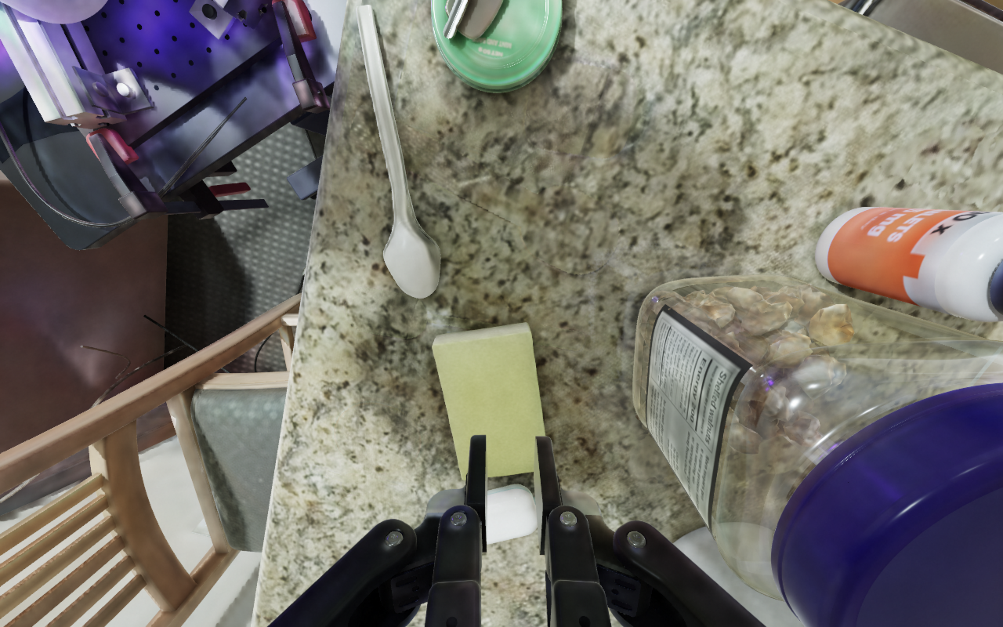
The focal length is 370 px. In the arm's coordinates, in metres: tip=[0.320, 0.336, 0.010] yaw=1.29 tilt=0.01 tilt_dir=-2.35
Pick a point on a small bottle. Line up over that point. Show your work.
Small bottle: at (893, 243)
Going straight down, the gripper lands at: (507, 354)
Offset right in the picture ≈ 0.205 m
Offset up in the picture ≈ 0.080 m
Picture right, in the arm's axes = (cos(yaw), sin(yaw)) = (cos(1.29), sin(1.29)) = (0.277, 0.961)
Picture up, in the arm's axes = (-sin(yaw), cos(yaw)) = (-0.961, 0.277)
Move = offset right × picture right + offset up × picture up = 0.205 × (0.277, 0.961) + 0.080 × (-0.961, 0.277) = (-0.020, 0.219) m
Target = tip + move = (0.320, 0.336) + (-0.020, 0.219) = (0.300, 0.555) m
Length of the move = √((-0.020)² + 0.219²) = 0.220 m
Lined up to begin with (within 0.02 m)? 0.220 ≥ 0.02, so no
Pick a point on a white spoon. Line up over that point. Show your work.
White spoon: at (414, 277)
Going straight down, the gripper lands at: (507, 354)
Offset right in the picture ≈ -0.062 m
Offset up in the picture ≈ 0.051 m
Picture right, in the arm's axes = (cos(yaw), sin(yaw)) = (cos(1.29), sin(1.29)) = (0.277, 0.961)
Picture up, in the arm's axes = (-sin(yaw), cos(yaw)) = (-0.961, 0.277)
Move = offset right × picture right + offset up × picture up = -0.062 × (0.277, 0.961) + 0.051 × (-0.961, 0.277) = (-0.066, -0.045) m
Target = tip + move = (0.320, 0.336) + (-0.066, -0.045) = (0.254, 0.291) m
Length of the move = √((-0.066)² + (-0.045)²) = 0.080 m
Lined up to begin with (within 0.02 m)? 0.080 ≥ 0.02, so no
